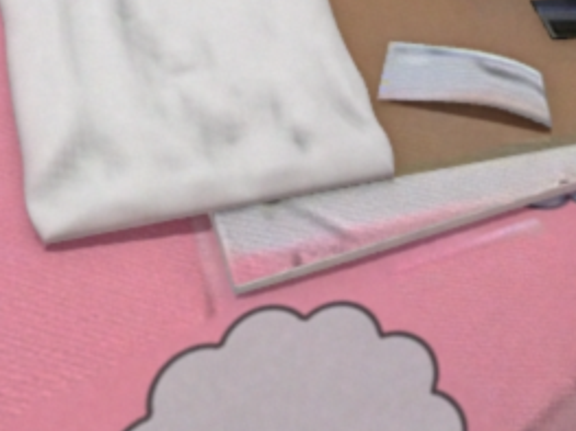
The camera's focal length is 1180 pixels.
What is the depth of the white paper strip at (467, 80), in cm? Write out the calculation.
True size ≈ 11.4 cm
Opposite edges: (383, 67), (547, 94)
Size in pixels = √((547 − 383)² + (94 − 67)²) = 166 px
Depth = focal length × true size / size in pixels = 1180 × 11.4 / 166 = 81.0 cm
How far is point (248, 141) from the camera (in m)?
0.71
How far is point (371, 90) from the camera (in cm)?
78.1
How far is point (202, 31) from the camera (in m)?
0.75
